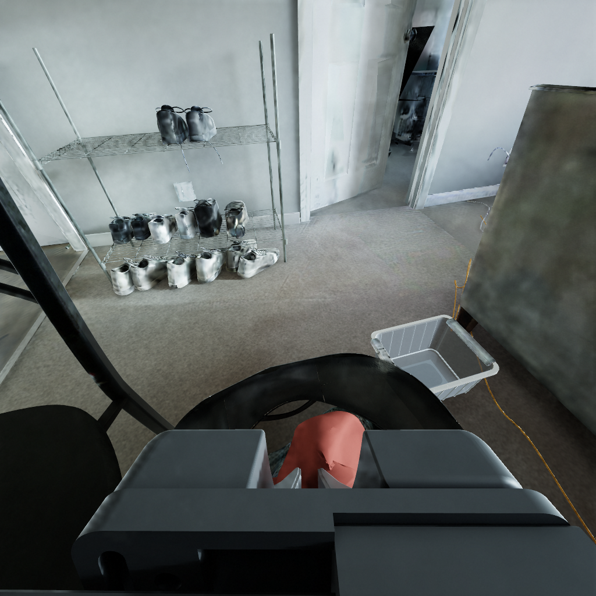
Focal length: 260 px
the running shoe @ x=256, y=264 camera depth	1377 millimetres.
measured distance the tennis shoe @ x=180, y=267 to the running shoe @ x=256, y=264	370 millimetres.
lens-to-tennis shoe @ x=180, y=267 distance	1287 millimetres.
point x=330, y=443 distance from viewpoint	144 millimetres.
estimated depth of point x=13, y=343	1100 millimetres.
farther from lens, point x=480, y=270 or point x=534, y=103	Point x=480, y=270.
